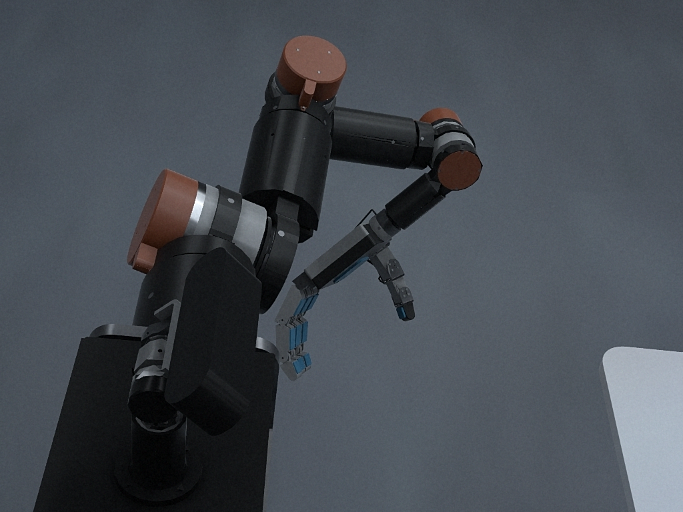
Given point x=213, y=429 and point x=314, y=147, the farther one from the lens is point x=314, y=147.
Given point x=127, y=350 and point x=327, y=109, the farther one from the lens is point x=327, y=109.
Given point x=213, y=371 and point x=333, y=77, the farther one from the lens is point x=333, y=77.
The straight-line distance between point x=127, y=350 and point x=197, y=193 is 0.31 m.
